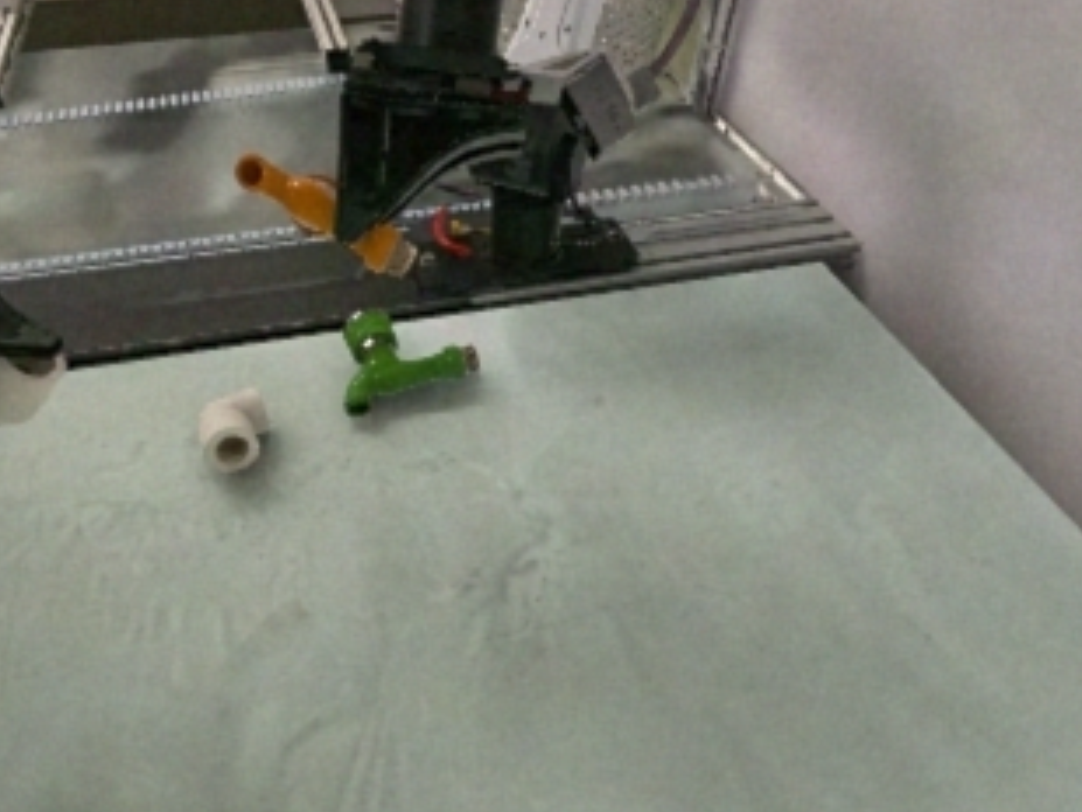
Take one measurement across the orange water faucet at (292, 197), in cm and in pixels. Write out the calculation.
Actual span ~ 5.6 cm
Edges: (238, 182), (335, 210)
Span in pixels = sqrt((335 - 238)**2 + (210 - 182)**2) = 101 px
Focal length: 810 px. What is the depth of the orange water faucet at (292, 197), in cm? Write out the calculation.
Distance from the camera = focal length * actual span / span in pixels = 810 * 5.6 / 101 = 44.9 cm
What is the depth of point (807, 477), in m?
0.559
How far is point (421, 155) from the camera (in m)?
0.454
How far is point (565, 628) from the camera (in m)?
0.481
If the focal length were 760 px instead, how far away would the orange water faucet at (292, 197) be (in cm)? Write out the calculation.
Distance from the camera = focal length * actual span / span in pixels = 760 * 5.6 / 101 = 42.1 cm
